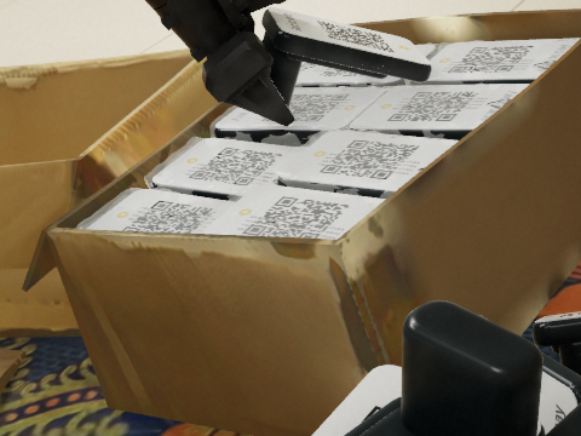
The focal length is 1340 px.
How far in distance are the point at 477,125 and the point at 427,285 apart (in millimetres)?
179

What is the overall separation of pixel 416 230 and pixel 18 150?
0.780 meters

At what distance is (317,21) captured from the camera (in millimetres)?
1291

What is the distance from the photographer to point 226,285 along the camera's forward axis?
3.365 ft

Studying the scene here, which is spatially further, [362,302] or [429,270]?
[429,270]

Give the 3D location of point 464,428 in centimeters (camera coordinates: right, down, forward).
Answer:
(7.8, 9.4, 60.1)

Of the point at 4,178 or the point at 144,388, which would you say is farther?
the point at 4,178

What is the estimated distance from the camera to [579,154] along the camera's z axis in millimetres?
1223

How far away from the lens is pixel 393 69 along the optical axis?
1235 mm

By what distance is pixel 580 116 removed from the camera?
1.219m

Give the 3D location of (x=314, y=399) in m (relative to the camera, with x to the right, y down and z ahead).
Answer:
(0.018, 0.140, 1.042)

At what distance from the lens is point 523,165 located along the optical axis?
1142 millimetres

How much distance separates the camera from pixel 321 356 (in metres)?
1.011

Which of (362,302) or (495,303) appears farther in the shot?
(495,303)

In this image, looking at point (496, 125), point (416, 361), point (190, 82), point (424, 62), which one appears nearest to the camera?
point (416, 361)

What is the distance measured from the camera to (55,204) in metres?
1.249

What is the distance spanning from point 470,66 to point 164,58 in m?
0.401

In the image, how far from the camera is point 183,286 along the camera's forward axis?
1057 millimetres

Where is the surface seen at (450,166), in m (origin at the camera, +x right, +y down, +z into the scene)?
(0.125, -0.040, 1.052)

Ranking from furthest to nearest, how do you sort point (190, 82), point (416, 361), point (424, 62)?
point (190, 82) > point (424, 62) > point (416, 361)

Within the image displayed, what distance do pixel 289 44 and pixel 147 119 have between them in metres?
0.211

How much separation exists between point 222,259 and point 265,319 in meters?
0.057

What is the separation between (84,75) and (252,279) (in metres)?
0.643
